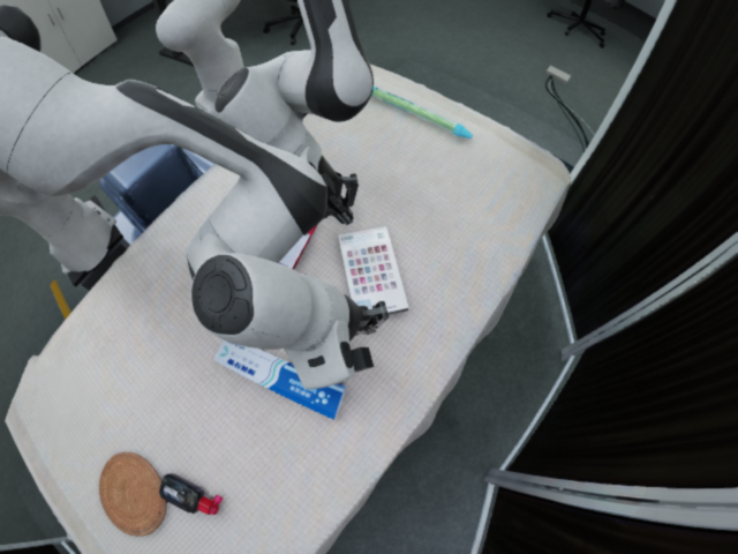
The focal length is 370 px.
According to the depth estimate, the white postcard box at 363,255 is 68.3cm from the camera.
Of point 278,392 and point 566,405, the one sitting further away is point 566,405.
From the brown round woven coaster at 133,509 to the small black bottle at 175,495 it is 12.0cm.
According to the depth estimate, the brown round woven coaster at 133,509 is 47.8cm from the camera.
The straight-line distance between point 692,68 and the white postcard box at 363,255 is 90.9cm.
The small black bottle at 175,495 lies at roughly 47.8cm from the camera.
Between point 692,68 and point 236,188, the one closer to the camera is point 236,188.
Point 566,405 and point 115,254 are 131.0cm apart.
